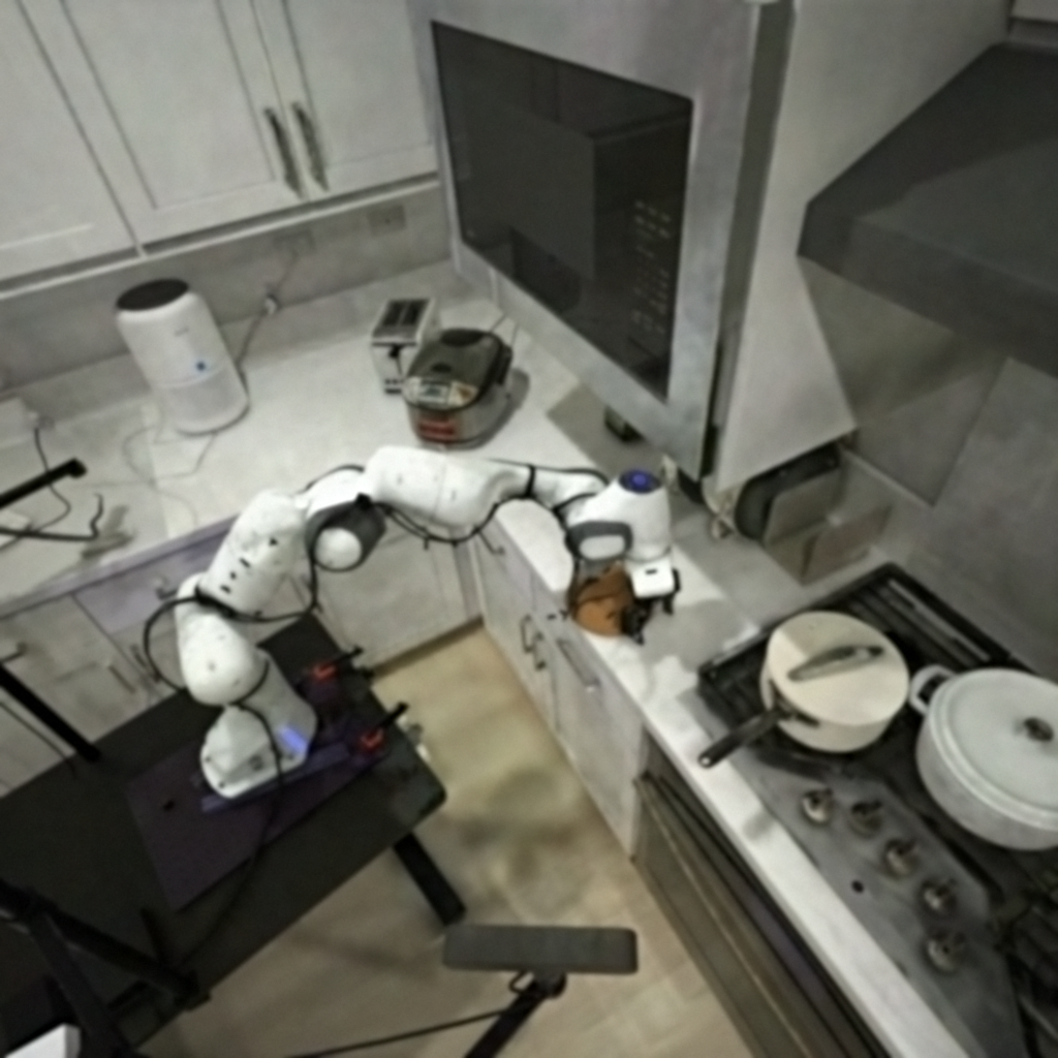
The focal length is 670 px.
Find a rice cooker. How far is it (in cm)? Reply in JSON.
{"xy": [452, 399], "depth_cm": 163.0}
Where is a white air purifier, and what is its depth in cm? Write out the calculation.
Pixel: (193, 377)
Endpoints: (144, 374), (219, 336)
Size in pixels = sqrt((219 - 144)^2 + (374 - 336)^2) = 84 px
True size ≈ 21.4 cm
Distance from the camera = focal length * true size / size in pixels = 670 * 21.4 / 84 = 170.7 cm
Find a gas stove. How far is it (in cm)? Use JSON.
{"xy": [719, 663], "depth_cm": 119.4}
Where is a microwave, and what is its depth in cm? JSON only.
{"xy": [520, 155], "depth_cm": 92.0}
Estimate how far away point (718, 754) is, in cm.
94.6
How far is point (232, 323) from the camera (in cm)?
200.8
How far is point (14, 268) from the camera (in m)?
1.408
